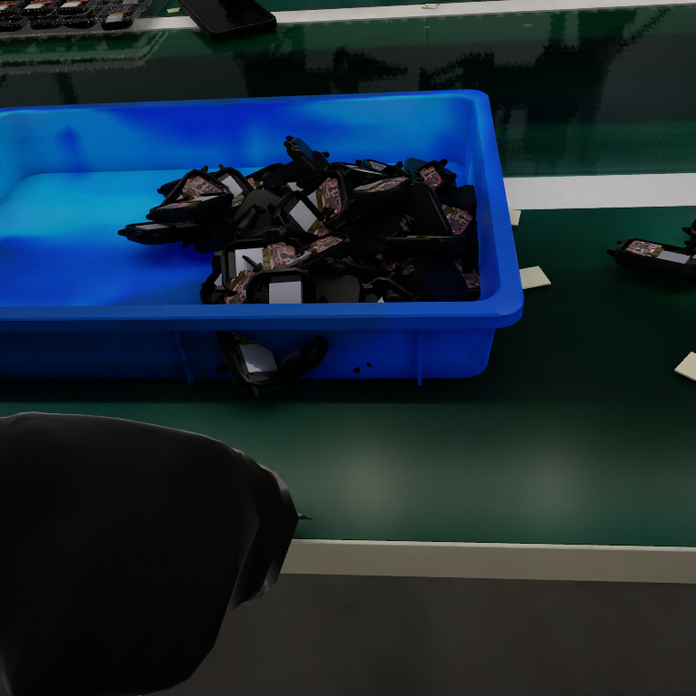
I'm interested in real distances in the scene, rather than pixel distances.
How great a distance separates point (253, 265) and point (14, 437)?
16.3 cm

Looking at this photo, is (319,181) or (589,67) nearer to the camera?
(319,181)

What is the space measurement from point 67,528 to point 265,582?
82 millimetres

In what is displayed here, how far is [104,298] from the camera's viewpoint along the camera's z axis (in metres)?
0.444

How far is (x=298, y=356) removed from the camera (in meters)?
0.364

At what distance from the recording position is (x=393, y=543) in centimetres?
30.5

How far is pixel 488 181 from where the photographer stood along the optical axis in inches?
16.61

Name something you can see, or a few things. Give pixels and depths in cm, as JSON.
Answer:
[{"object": "black watch units", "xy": [174, 214], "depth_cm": 43.4}]

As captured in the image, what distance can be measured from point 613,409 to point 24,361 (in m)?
0.304

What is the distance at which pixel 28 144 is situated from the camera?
56.4cm

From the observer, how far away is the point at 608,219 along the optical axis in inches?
18.90

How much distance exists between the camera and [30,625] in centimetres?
22.3

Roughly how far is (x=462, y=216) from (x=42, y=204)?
1.027ft

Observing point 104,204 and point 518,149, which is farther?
point 518,149

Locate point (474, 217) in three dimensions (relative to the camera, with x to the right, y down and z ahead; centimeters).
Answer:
(7.9, -8.1, 45.2)

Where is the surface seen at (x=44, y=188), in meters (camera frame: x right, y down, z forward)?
(-0.233, -0.123, 0.559)

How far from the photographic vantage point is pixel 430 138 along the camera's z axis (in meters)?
0.538

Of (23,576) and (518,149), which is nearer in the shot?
(23,576)
